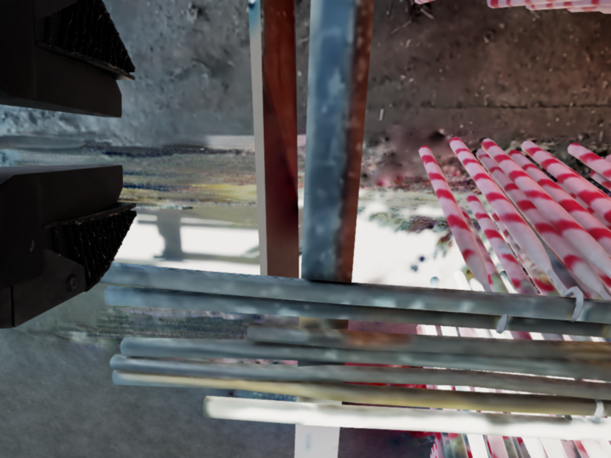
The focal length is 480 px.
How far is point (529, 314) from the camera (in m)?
0.232
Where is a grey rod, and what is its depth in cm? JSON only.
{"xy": [360, 296], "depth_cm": 23.7}
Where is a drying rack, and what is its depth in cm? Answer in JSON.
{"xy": [326, 175], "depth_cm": 22.2}
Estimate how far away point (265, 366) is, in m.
0.266
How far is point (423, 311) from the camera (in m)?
0.240
